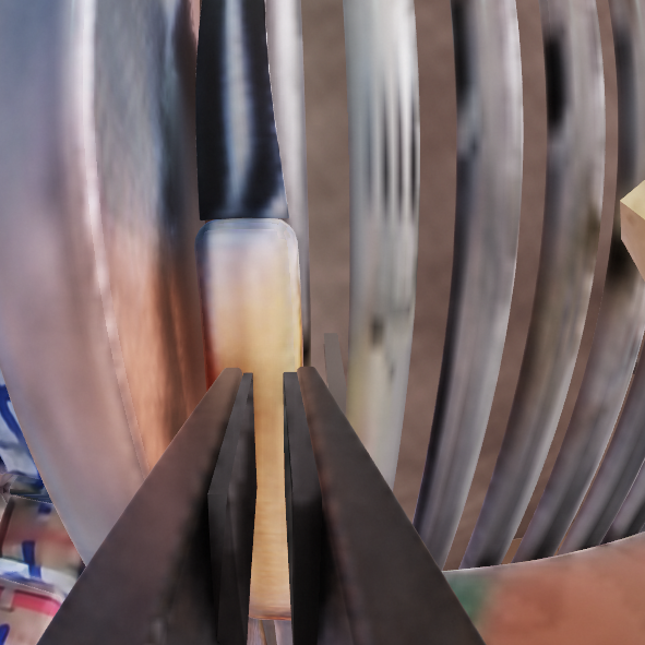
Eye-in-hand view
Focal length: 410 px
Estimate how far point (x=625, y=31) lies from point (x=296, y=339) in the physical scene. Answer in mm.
152 millimetres
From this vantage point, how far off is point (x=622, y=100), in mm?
102 millimetres
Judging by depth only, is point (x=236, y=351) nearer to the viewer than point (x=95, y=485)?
No
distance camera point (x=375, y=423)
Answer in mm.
128 millimetres
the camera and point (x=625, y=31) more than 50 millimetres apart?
Yes
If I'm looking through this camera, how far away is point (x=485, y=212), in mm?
107 millimetres
